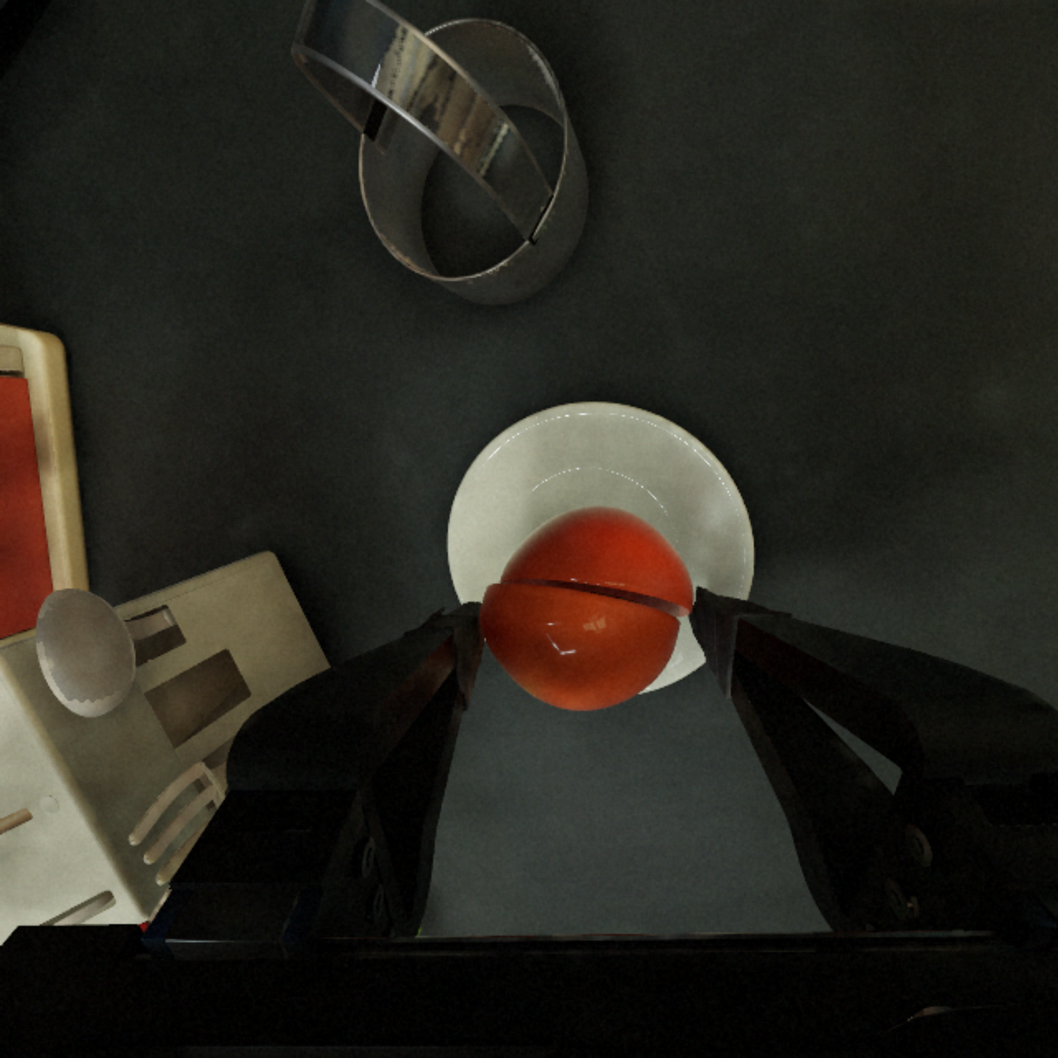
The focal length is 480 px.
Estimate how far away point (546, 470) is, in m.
0.160
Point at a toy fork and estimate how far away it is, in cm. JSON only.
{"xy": [217, 786], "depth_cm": 13.5}
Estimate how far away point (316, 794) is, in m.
0.068
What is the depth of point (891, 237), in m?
0.126
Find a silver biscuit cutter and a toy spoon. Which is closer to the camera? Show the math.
Silver biscuit cutter: at (460, 109), depth ≈ 8.5 cm
Toy spoon: at (81, 640), depth ≈ 10.8 cm
Compare the depths: 8.5 < 10.8
Closer: silver biscuit cutter
